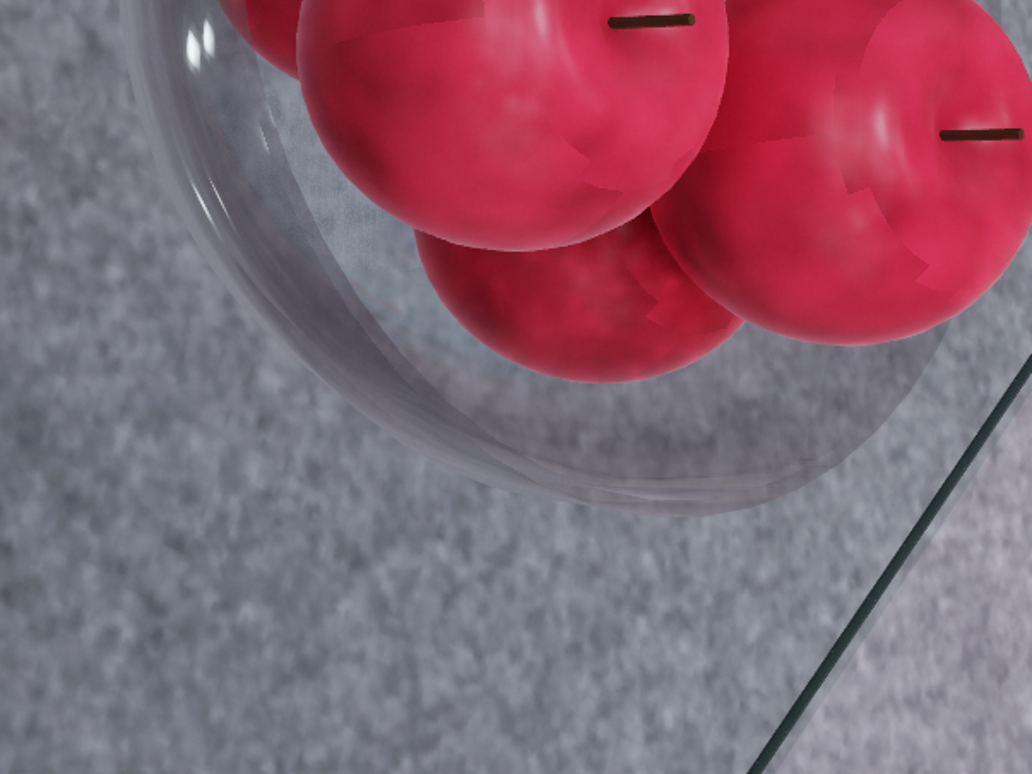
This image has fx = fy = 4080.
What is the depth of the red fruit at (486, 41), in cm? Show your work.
Real span ~ 6.9 cm
Opposite edges: (296, 41), (728, 41)
Span in pixels = 728 - 296 = 432 px
Depth = focal length * real span / span in pixels = 4080 * 6.9 / 432 = 65.2 cm
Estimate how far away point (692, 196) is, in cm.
69.4
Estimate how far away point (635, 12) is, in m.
0.653
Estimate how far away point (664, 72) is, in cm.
65.0
